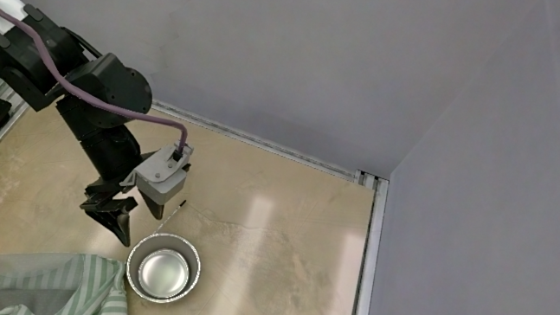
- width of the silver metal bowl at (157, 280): 118 millimeters
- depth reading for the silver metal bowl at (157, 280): 690 millimeters
